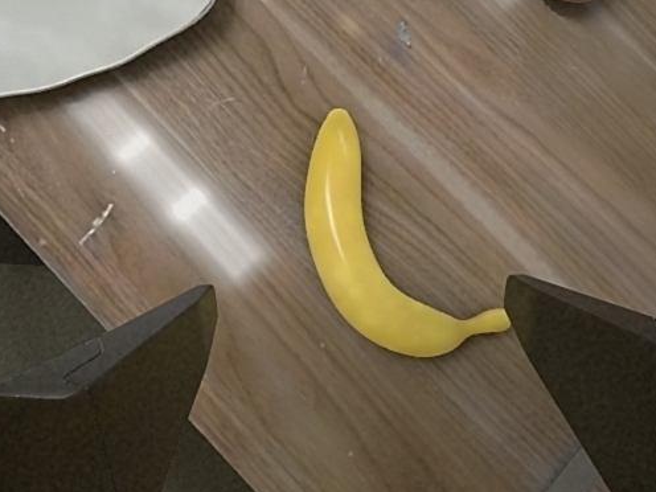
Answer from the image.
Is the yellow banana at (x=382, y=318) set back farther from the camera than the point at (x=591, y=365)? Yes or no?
Yes.

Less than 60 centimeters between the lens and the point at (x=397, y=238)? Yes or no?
Yes.

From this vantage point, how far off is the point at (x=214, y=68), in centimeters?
25.9

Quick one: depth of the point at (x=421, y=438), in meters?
0.254

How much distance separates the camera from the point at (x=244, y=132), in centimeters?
25.8

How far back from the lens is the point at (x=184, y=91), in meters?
0.256

